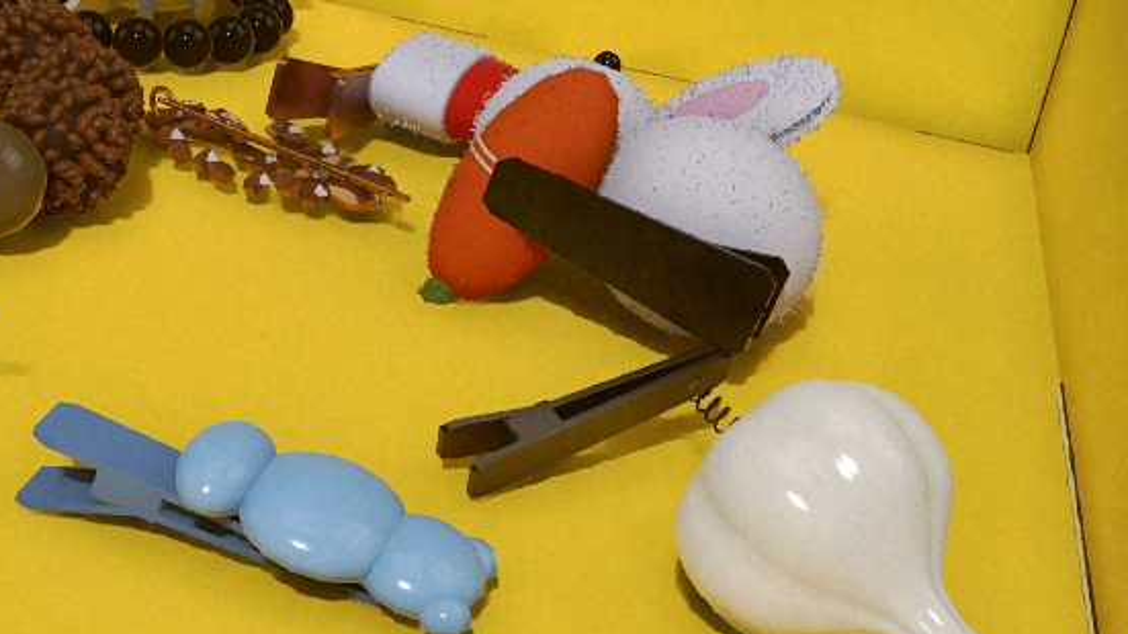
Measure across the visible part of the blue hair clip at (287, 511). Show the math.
True span ~ 5.6 cm
Edge pixels: (33, 432), (492, 576)
Span in the image = sqrt((492 - 33)**2 + (576 - 432)**2) = 481 px
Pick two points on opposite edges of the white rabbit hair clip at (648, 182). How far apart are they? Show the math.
True span ~ 5.3 cm
Edge pixels: (467, 152), (824, 212)
Span in the image = sqrt((824 - 467)**2 + (212 - 152)**2) = 362 px
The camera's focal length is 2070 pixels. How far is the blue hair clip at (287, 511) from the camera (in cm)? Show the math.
Distance from the camera = focal length * true span / span in the image = 2070 * 5.6 / 481 = 24.1 cm
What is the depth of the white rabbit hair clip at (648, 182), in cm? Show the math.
Distance from the camera = focal length * true span / span in the image = 2070 * 5.3 / 362 = 30.3 cm
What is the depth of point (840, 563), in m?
0.228
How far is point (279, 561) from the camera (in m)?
0.231
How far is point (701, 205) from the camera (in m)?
0.296
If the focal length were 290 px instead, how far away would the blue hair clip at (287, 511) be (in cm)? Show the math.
Distance from the camera = focal length * true span / span in the image = 290 * 5.6 / 481 = 3.4 cm
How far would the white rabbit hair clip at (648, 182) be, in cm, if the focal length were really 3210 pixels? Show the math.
Distance from the camera = focal length * true span / span in the image = 3210 * 5.3 / 362 = 47.0 cm
